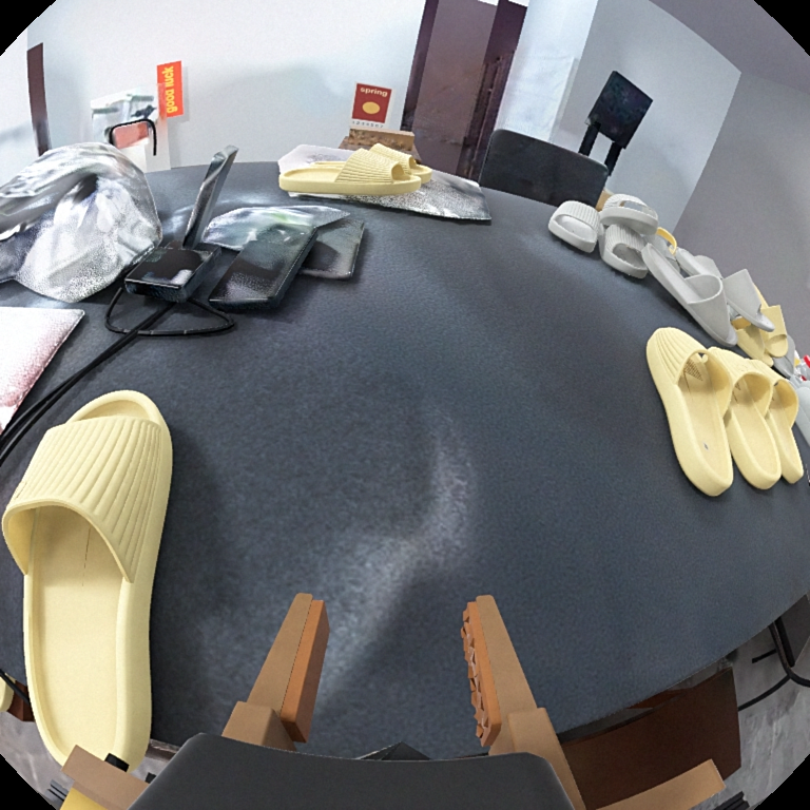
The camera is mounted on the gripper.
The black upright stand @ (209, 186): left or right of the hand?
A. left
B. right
A
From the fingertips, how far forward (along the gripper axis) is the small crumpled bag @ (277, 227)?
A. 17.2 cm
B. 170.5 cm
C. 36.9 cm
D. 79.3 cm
C
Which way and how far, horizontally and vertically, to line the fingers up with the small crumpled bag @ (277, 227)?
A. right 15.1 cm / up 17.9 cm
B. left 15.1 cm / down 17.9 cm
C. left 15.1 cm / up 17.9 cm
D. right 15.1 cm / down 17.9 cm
C
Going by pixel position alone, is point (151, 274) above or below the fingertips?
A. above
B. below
A
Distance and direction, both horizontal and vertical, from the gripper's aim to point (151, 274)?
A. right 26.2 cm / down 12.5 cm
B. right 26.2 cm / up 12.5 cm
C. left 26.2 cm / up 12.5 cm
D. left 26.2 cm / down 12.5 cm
C
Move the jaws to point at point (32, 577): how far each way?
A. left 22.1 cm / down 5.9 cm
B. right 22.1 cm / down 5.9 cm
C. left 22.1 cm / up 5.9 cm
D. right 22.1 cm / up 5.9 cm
A
